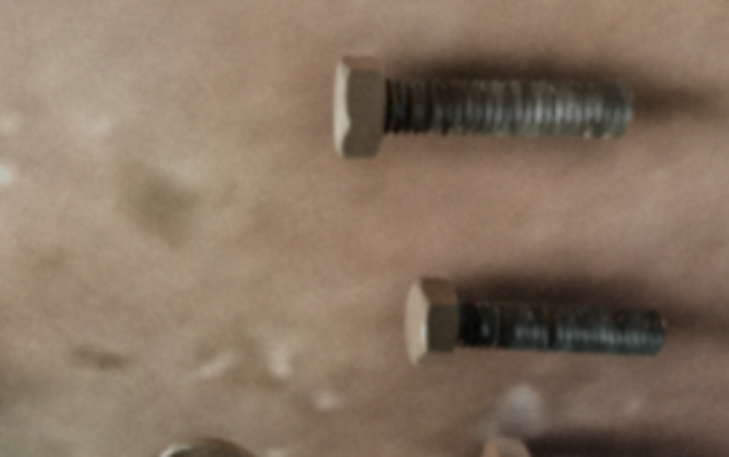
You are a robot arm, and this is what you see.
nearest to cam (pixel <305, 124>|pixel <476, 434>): Pixel <305, 124>
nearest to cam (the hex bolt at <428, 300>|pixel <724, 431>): The hex bolt at <428, 300>
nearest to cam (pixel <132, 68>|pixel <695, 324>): Pixel <132, 68>
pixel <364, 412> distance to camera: 16.1 cm
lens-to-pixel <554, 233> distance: 14.0 cm
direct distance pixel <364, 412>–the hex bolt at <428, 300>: 4.1 cm
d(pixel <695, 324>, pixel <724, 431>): 3.0 cm
